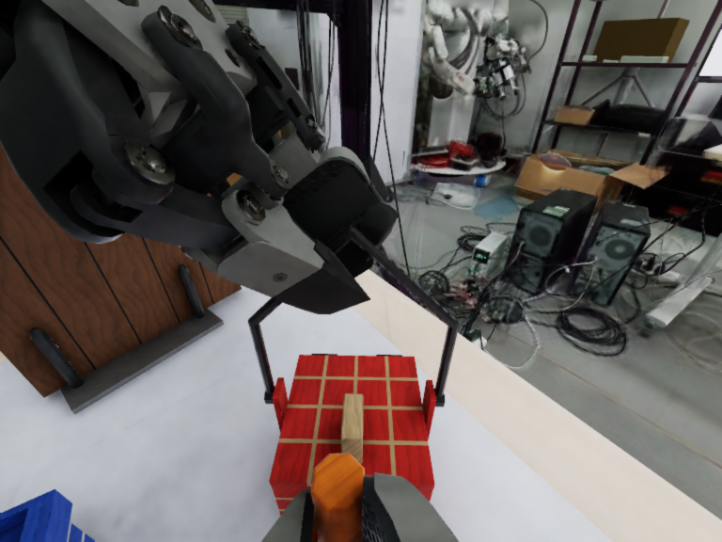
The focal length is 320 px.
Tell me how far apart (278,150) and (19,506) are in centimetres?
17.2

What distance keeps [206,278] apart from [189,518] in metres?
0.19

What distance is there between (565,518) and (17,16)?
28.1cm

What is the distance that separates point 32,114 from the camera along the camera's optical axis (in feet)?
0.17

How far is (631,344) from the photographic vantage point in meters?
1.13

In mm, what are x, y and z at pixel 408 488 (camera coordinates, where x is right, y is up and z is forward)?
(10, -44, 65)

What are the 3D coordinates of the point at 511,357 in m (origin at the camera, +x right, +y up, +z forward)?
(0.518, -0.295, 1.090)

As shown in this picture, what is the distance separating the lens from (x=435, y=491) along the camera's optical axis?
0.19 metres

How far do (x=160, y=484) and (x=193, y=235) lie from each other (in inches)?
7.93

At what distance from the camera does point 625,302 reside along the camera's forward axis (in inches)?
52.19

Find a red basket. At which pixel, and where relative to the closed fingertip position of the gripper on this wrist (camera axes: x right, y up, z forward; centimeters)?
[380, 438], offset (1.5, -1.6, 5.7)

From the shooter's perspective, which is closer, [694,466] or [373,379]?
[373,379]

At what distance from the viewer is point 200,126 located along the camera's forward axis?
0.219ft

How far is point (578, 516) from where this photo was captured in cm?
17.9

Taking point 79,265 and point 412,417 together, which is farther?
point 79,265

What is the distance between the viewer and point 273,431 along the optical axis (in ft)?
0.72

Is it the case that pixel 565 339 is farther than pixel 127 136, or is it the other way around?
pixel 565 339

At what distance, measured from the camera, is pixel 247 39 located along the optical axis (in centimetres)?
9.4
